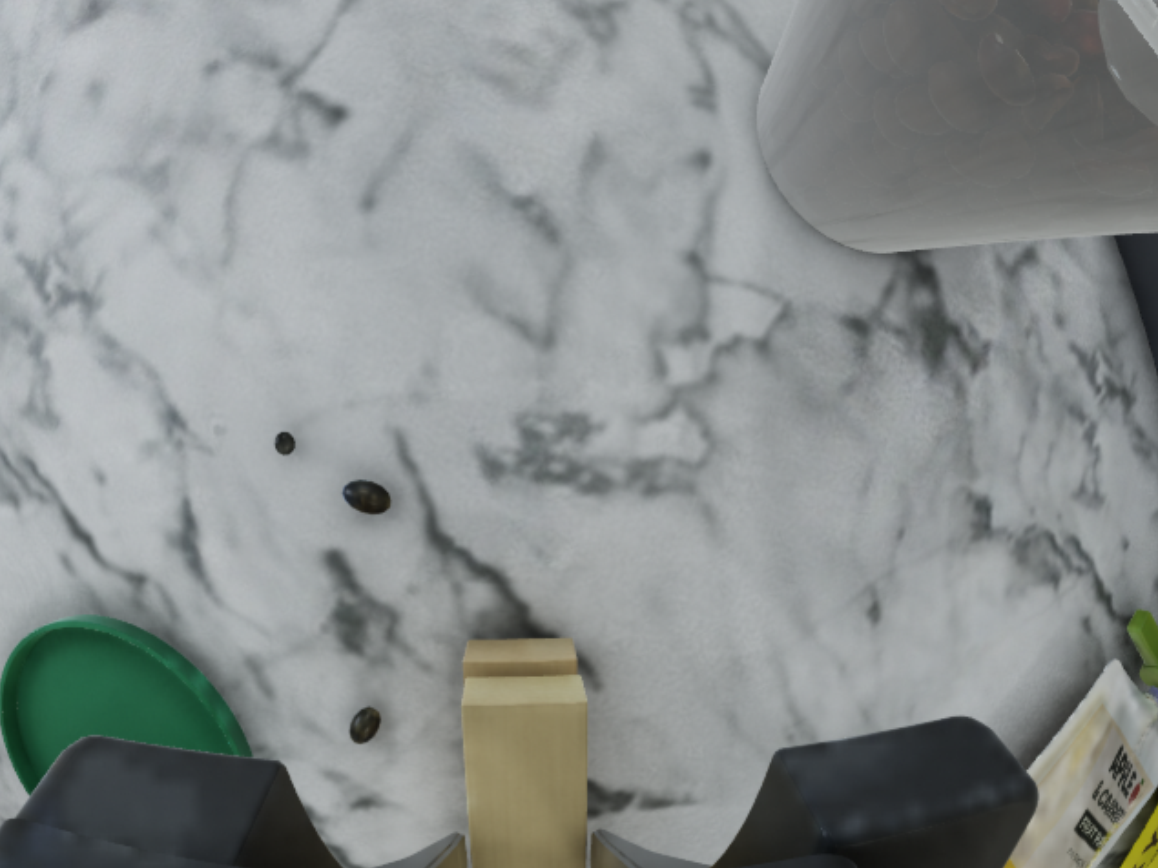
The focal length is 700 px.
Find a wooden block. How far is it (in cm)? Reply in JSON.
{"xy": [537, 763], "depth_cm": 12.9}
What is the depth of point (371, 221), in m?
0.157
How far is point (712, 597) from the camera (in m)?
0.161
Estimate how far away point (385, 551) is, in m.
0.159
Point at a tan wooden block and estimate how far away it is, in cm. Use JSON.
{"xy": [498, 651], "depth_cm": 15.0}
